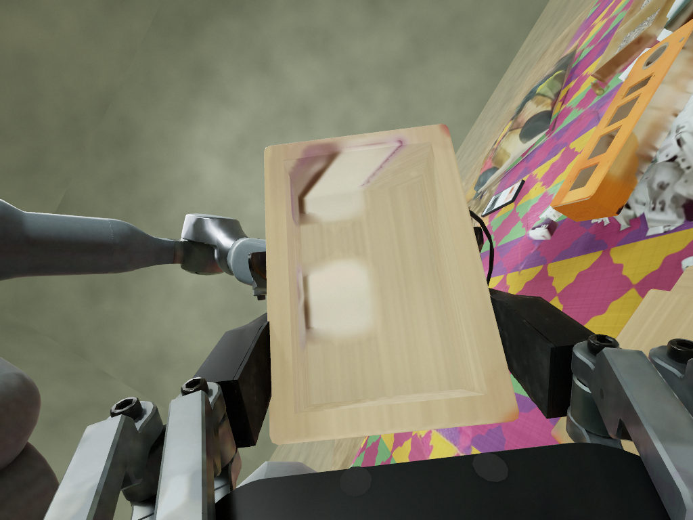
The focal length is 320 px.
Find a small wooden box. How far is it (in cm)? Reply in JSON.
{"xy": [387, 305], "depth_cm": 13.9}
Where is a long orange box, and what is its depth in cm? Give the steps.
Pixel: (638, 74)
Edges: (569, 203), (671, 33)
Apparent span = sqrt((671 - 569)^2 + (203 - 33)^2) = 198 px
Physical span ≈ 24.3 cm
Depth = focal length * physical span / apparent span = 320 * 24.3 / 198 = 39.3 cm
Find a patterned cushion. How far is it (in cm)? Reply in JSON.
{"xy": [523, 131], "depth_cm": 91.9}
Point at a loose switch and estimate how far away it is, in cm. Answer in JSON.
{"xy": [538, 231], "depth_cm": 59.3}
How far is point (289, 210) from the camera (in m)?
0.130
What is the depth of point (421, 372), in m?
0.129
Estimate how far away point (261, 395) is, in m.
0.091
